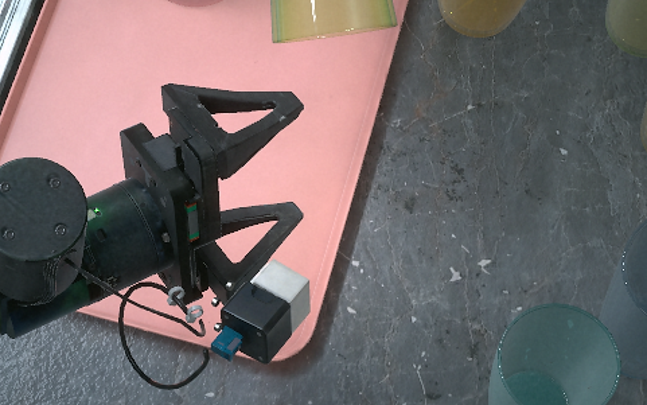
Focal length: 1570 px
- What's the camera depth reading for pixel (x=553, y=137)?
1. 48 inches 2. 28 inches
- 1.
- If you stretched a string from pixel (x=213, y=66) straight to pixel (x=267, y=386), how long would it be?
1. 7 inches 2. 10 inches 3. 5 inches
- 2.
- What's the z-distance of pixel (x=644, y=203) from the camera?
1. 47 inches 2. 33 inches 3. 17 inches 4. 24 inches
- 1.
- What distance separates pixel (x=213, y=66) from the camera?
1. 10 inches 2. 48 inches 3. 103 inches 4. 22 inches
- 2.
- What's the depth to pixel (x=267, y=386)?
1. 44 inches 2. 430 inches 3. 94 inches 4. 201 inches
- 1.
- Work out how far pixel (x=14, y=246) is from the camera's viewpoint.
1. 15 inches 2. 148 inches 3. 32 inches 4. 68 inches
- 3.
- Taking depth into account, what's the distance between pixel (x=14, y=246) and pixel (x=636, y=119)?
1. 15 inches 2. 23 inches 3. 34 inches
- 2.
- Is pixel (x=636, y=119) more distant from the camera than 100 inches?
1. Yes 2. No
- 2.
